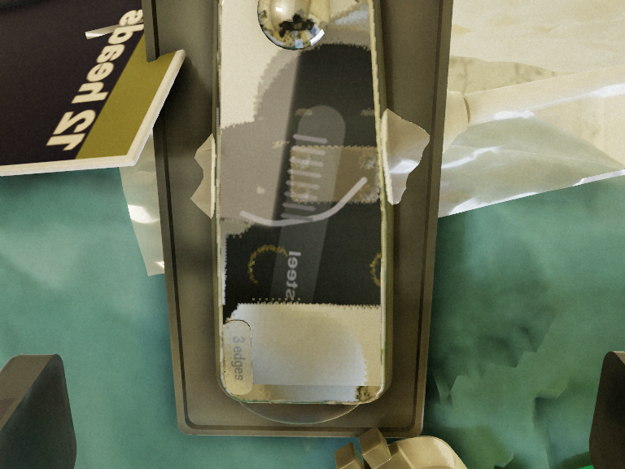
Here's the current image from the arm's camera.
### I wonder if the point at (x=274, y=166) is further away from the camera than the point at (x=574, y=330).
(1) Yes
(2) No
(2) No

### Please report the distance between the lens and the point at (x=391, y=458).
(1) 7.7 cm
(2) 2.1 cm
(3) 4.0 cm
(4) 14.8 cm
(4) 14.8 cm

### Please give distance of the point at (x=316, y=254) from the point at (x=347, y=284).
1.0 cm

### Taking 8.7 cm as the threshold, is the point at (x=430, y=197) beyond it from the camera?
(1) No
(2) Yes
(2) Yes

### What's the range from the camera to the point at (x=347, y=284)?
(1) 13.9 cm
(2) 7.2 cm
(1) 13.9 cm

### Can you tell how far the point at (x=452, y=254) is from the camera?
(1) 16.2 cm
(2) 7.8 cm
(1) 16.2 cm

